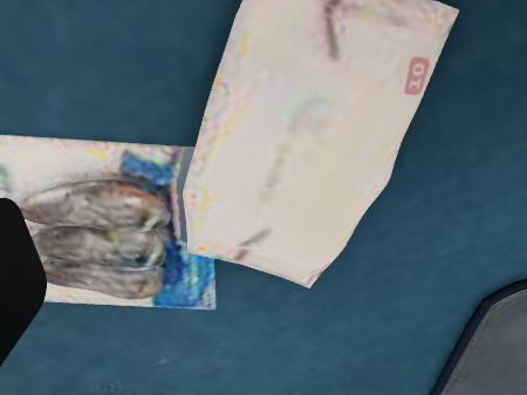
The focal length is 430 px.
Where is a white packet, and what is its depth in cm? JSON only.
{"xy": [314, 108], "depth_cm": 19.9}
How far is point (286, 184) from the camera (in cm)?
21.9
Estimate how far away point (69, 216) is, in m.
0.24
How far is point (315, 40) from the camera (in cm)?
18.8
